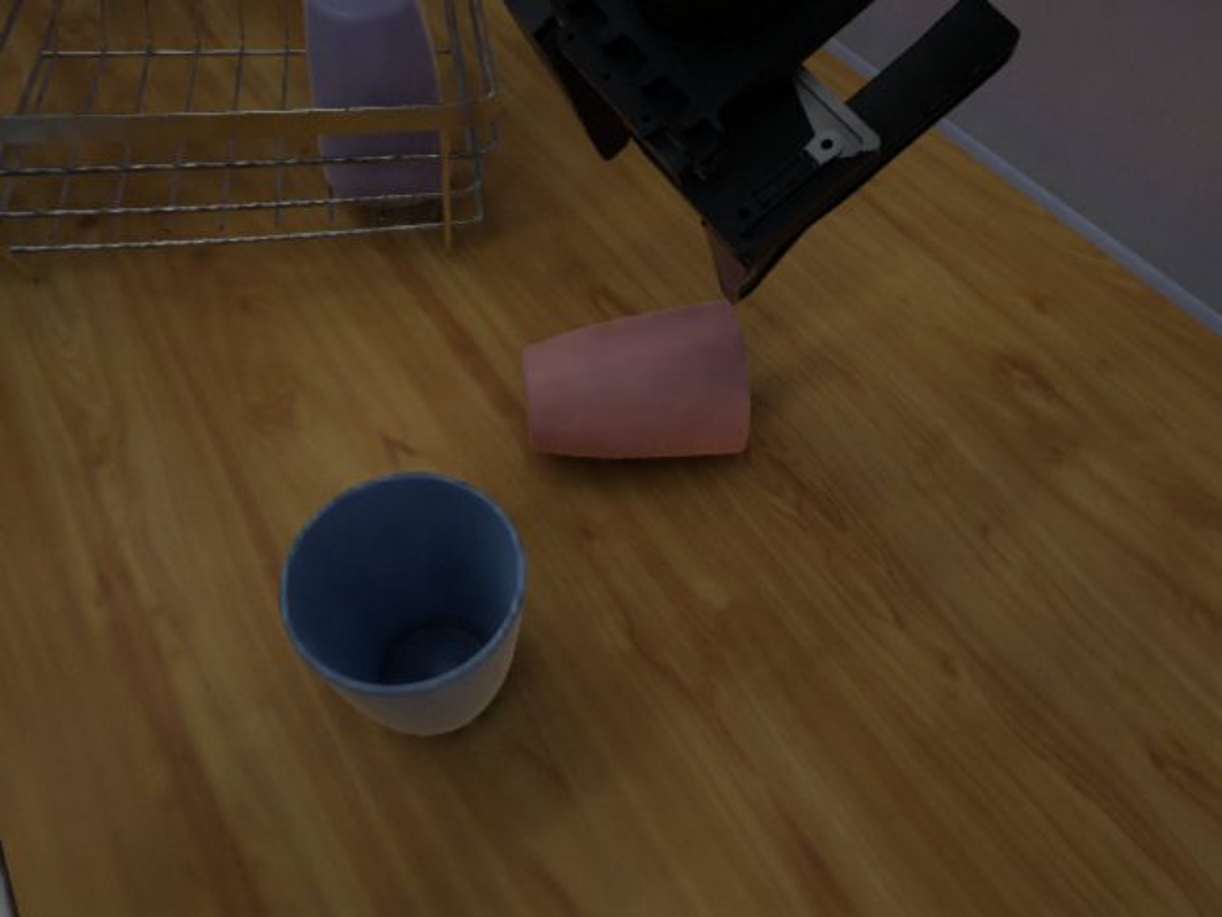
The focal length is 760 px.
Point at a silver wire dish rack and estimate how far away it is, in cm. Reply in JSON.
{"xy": [121, 130], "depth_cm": 35.5}
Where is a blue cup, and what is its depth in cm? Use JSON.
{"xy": [396, 577], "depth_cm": 31.6}
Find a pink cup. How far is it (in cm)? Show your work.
Position in the image: (669, 398)
Edge pixels: (525, 396), (748, 374)
Size in the image = √((748 - 525)² + (396 - 374)²) = 224 px
Real size ≈ 10.6 cm
Depth = focal length × real size / size in the image = 760 × 10.6 / 224 = 36.0 cm
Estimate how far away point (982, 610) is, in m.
0.378
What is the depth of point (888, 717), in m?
0.344
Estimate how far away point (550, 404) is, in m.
0.360
